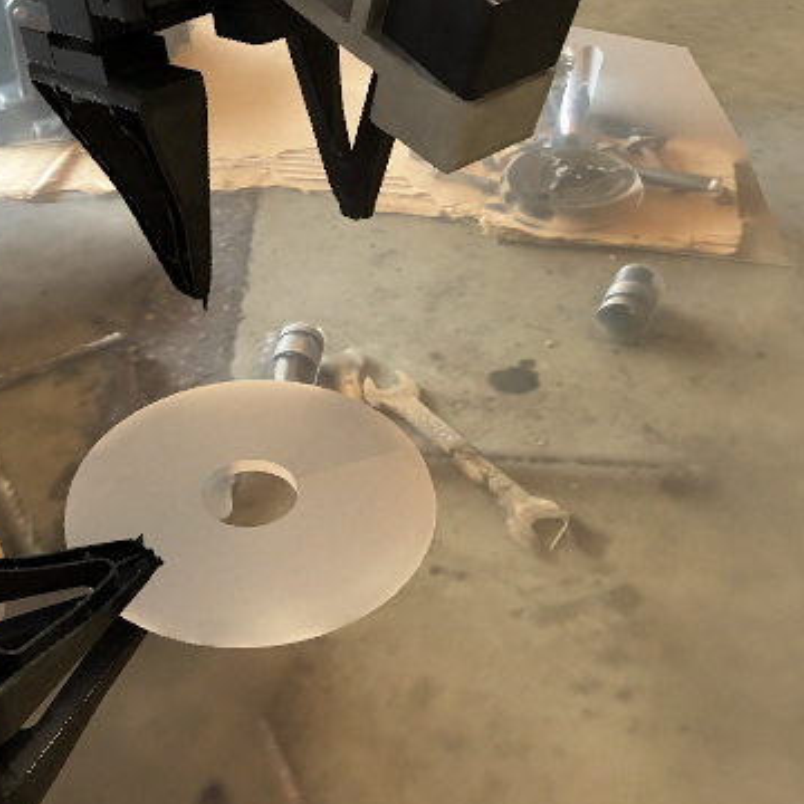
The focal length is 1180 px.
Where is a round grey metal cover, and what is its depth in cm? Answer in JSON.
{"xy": [575, 186], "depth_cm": 71.7}
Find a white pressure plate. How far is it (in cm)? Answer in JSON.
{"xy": [307, 584], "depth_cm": 35.6}
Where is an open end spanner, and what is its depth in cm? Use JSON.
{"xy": [534, 528], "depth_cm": 50.7}
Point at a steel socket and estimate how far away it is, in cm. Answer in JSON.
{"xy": [637, 307], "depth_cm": 60.9}
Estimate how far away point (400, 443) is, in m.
0.406
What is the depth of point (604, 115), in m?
0.824
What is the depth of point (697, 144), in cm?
78.3
